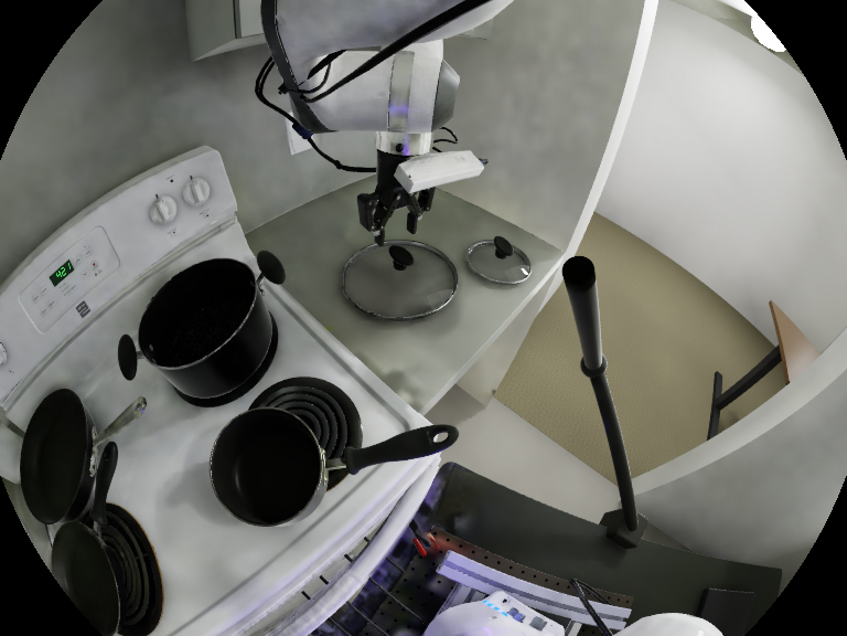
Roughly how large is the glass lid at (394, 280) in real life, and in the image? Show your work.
Physical span ≈ 22.8 cm
Edges: (341, 280), (458, 280)
Apparent span = 458 - 341 = 117 px
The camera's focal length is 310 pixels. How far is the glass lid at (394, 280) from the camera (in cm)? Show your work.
Depth = focal length × physical span / apparent span = 310 × 22.8 / 117 = 60.4 cm
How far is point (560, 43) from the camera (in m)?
0.41
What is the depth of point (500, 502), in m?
0.50
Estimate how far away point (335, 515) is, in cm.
33.1
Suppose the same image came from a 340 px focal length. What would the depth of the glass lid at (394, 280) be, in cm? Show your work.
Depth = focal length × physical span / apparent span = 340 × 22.8 / 117 = 66.3 cm
